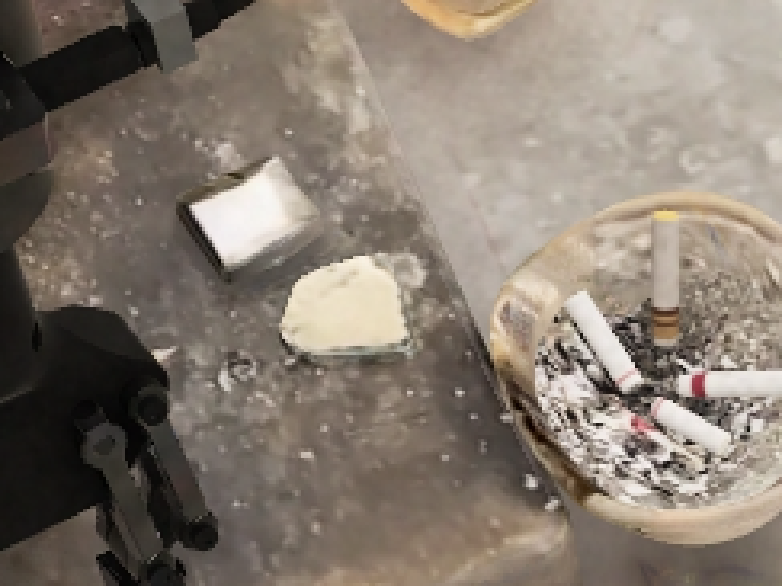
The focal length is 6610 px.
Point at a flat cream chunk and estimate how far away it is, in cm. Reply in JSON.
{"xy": [350, 318], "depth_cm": 165.8}
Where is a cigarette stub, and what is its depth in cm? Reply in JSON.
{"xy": [668, 228], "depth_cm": 166.5}
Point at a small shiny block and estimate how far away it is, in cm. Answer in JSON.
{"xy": [219, 222], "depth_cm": 166.6}
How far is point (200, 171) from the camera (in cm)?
168.5
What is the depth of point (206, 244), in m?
1.66
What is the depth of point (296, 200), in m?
1.67
